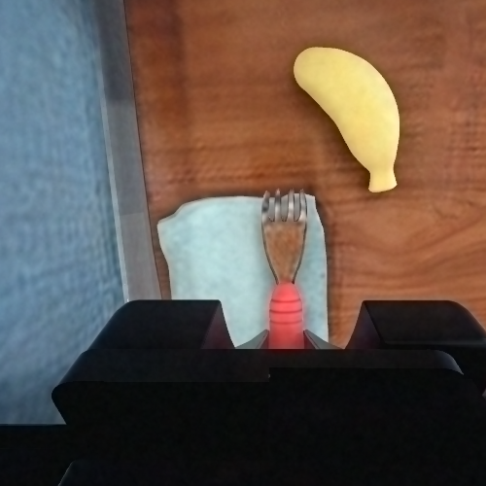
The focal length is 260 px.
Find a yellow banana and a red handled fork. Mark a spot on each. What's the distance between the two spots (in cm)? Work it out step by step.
Yellow banana: at (356, 102), depth ≈ 14.3 cm
Red handled fork: at (276, 245), depth ≈ 14.8 cm
Difference across the image ≈ 9.0 cm
Depth difference = 14.8 - 14.3 = 0.5 cm
Distance = √(difference across the image² + depth difference²) = √(9.0² + 0.5²) = 9.0 cm
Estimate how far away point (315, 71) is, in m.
0.145
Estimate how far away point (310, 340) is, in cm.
11.8
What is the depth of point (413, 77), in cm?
16.8
